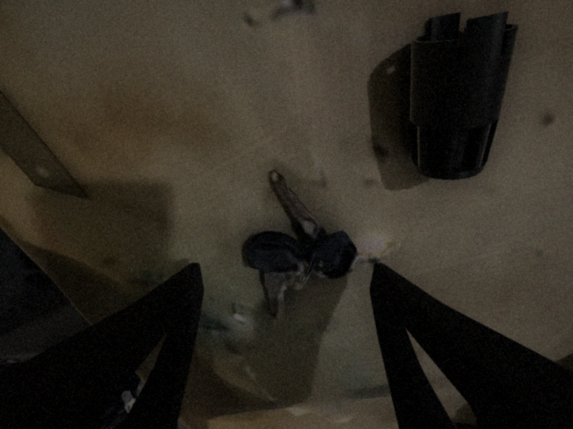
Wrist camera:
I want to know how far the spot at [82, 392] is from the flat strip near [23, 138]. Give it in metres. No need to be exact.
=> approximately 0.10 m
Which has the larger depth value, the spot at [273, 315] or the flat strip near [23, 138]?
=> the spot at [273, 315]
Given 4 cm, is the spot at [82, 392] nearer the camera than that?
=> no
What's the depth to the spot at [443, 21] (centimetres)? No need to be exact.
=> approximately 9 cm
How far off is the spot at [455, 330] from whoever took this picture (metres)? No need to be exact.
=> approximately 0.07 m
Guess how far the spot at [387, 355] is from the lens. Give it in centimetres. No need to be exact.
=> approximately 10 cm
